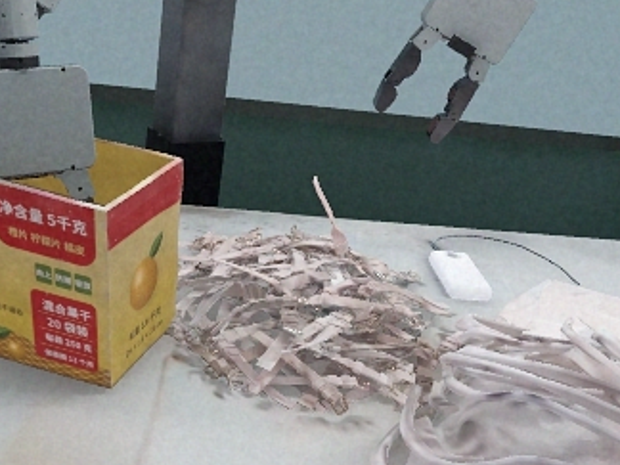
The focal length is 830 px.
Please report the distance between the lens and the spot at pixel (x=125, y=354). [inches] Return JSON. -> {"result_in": 40.1}
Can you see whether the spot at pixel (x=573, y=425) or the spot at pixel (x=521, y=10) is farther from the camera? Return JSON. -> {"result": "spot at pixel (x=521, y=10)"}
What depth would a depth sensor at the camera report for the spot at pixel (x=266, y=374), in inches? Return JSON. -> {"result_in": 41.6}
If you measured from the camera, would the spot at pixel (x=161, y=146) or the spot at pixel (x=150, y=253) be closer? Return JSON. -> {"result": "spot at pixel (x=150, y=253)"}
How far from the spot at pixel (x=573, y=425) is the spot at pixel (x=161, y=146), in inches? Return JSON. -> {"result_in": 46.2}
